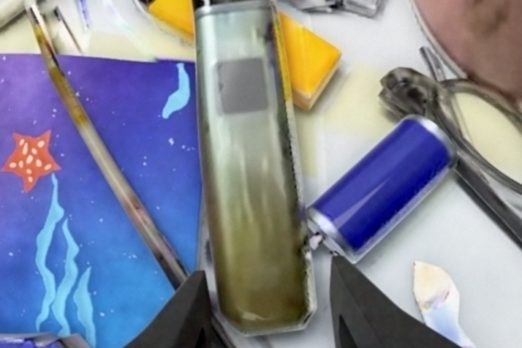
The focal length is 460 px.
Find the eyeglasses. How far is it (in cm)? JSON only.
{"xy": [403, 90], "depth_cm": 13.3}
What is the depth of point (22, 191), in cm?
13.1
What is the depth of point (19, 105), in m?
0.136
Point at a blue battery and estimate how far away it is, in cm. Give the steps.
Location: (379, 194)
Endpoints: (323, 242), (443, 131)
Apparent size = √((443 − 323)² + (242 − 131)²) = 163 px
Actual size ≈ 4.6 cm
Distance from the camera = focal length × actual size ÷ apparent size = 460 × 4.6 ÷ 163 = 13.0 cm
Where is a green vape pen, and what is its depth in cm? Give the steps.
Location: (243, 150)
Endpoints: (198, 142), (296, 130)
Apparent size = √((296 − 198)² + (142 − 130)²) = 99 px
Actual size ≈ 2.6 cm
Distance from the camera = focal length × actual size ÷ apparent size = 460 × 2.6 ÷ 99 = 12.1 cm
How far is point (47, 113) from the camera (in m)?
0.135
